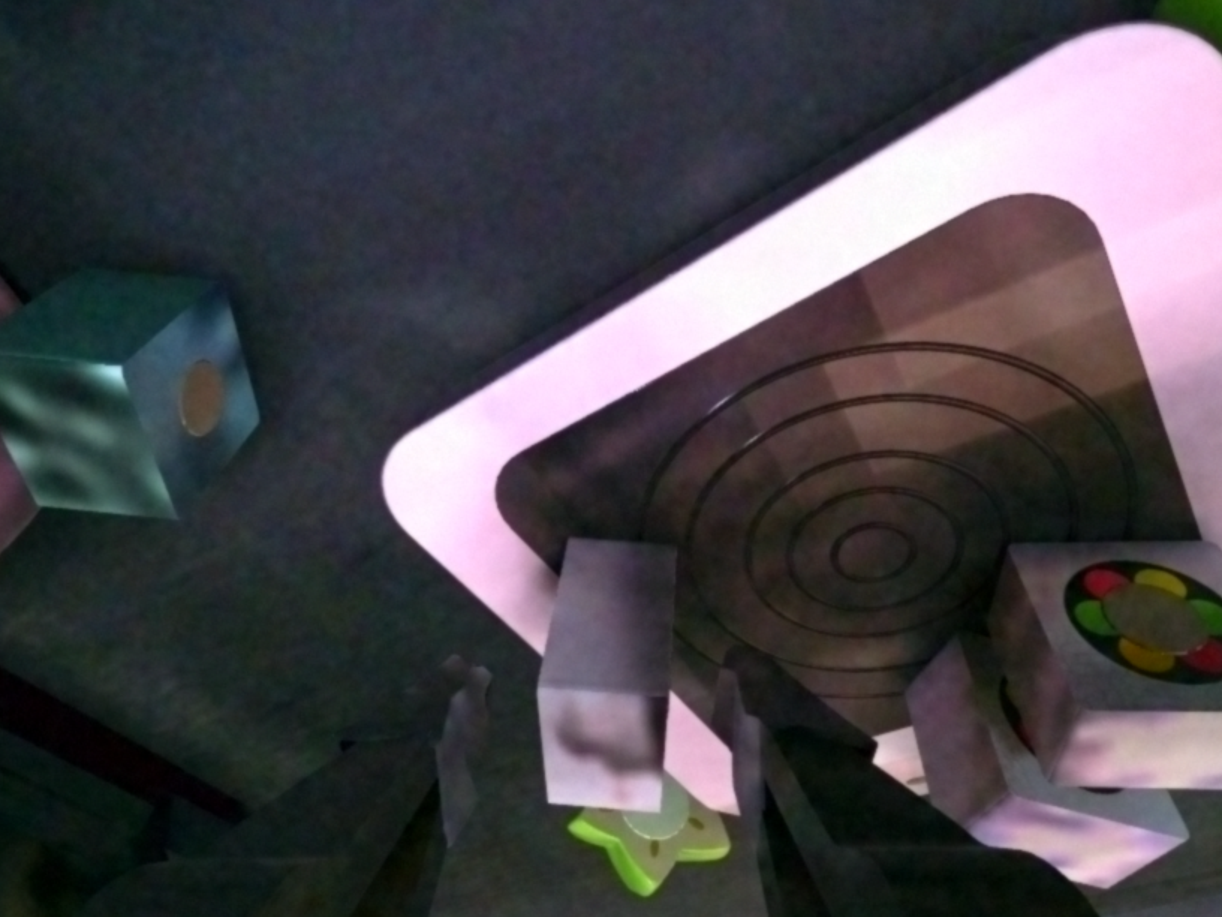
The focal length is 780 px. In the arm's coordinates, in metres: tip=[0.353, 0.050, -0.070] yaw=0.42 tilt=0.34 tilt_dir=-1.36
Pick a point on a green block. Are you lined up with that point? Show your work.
Green block: at (134, 358)
Where the gripper would land: (610, 633)
Gap right in the image ~ -0.086 m
Gap up in the image ~ 0.053 m
Image right, in the arm's axes = (cos(yaw), sin(yaw)) = (cos(0.42), sin(0.42)) = (0.913, 0.408)
Image up, in the arm's axes = (-sin(yaw), cos(yaw)) = (-0.408, 0.913)
Move = gap right * image right + gap up * image up = -0.086 * (0.913, 0.408) + 0.053 * (-0.408, 0.913) = (-0.100, 0.013) m
Target = tip + move = (0.353, 0.050) + (-0.100, 0.013) = (0.253, 0.063) m
Length of the move = sqrt((-0.100)**2 + 0.013**2) = 0.101 m
Lined up (within 0.02 m)? 0.101 >= 0.02, so no
